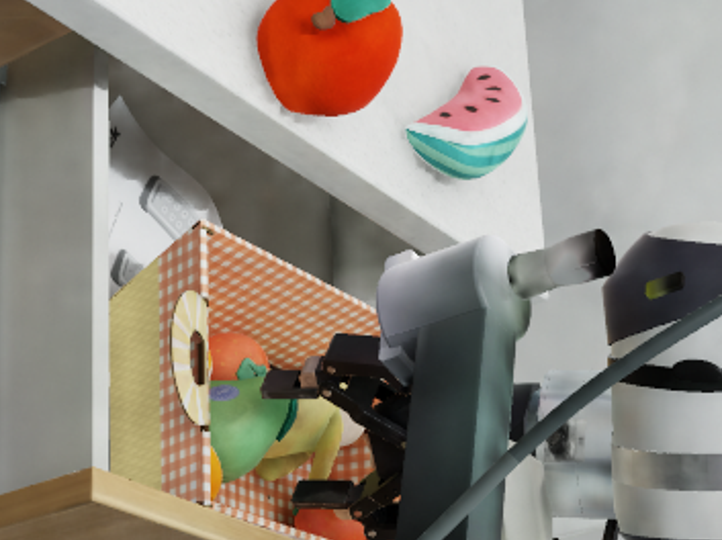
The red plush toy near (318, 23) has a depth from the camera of 0.978 meters.
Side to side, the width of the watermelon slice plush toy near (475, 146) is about 0.057 meters.
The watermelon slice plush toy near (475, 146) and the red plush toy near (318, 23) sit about 0.203 meters from each other.
